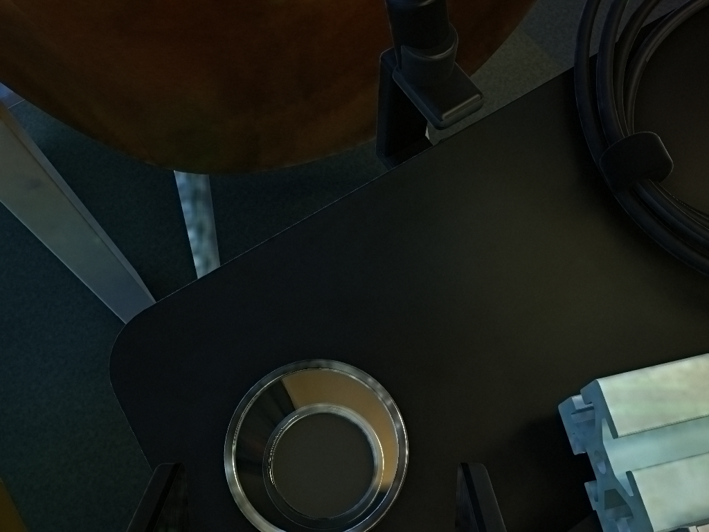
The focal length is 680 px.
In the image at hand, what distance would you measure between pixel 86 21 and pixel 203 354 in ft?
0.753

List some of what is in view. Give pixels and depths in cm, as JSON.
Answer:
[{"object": "small glass", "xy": [300, 431], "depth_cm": 21.4}]

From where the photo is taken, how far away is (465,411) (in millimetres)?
226

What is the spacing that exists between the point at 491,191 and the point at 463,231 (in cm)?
2.0

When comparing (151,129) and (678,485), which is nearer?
(678,485)

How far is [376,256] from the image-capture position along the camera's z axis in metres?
0.247

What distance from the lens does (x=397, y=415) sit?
0.184 m

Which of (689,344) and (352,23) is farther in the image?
(352,23)

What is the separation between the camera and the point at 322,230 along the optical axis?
25.1 centimetres

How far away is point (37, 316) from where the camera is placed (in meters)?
1.055

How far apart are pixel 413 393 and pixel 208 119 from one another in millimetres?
343

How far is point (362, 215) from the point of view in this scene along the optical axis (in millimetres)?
253

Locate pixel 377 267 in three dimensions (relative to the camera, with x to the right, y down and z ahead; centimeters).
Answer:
(0.8, 0.0, 24.5)

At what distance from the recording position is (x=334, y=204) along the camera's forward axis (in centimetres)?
25.5

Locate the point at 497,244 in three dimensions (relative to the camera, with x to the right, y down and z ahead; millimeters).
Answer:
(52, -8, 248)

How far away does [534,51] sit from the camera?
1254 millimetres

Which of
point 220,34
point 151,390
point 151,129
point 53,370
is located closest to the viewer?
point 151,390

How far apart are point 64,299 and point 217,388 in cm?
93.1
